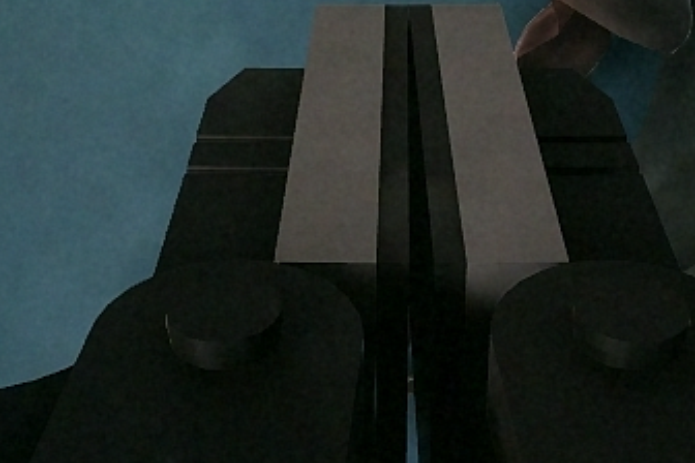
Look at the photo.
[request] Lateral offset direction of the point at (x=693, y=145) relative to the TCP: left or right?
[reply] Right
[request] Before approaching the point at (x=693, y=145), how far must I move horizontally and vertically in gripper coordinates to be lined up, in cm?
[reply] Right by 4.4 cm / down by 4.4 cm
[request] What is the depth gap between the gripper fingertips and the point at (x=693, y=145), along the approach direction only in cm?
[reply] ~8.5 cm
